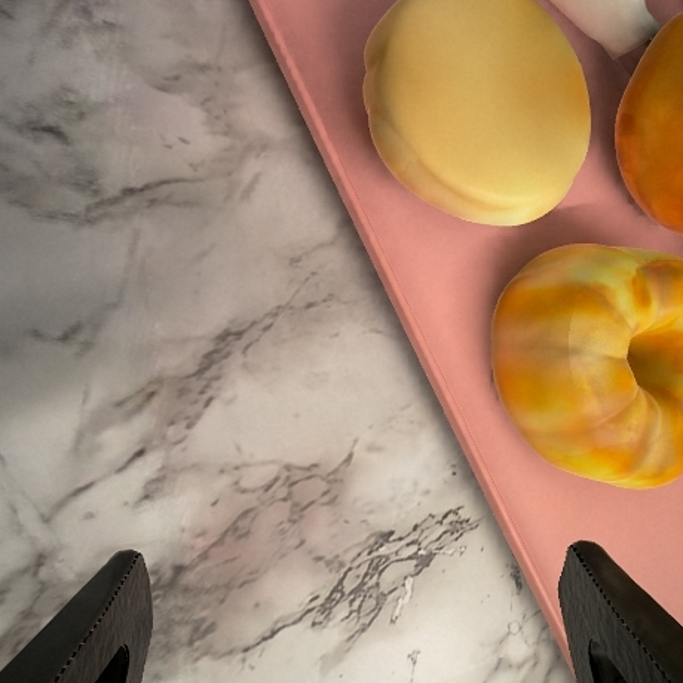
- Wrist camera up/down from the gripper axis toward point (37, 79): Up.
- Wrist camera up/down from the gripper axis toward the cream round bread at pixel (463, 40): Up.
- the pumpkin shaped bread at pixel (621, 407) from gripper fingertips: 4.9 inches.
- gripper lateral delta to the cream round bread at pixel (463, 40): Right 1.4 inches.
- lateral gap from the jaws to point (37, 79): Left 3.6 inches.
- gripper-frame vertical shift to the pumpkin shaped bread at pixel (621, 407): Down 1.2 inches.
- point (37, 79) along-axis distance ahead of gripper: 4.6 inches.
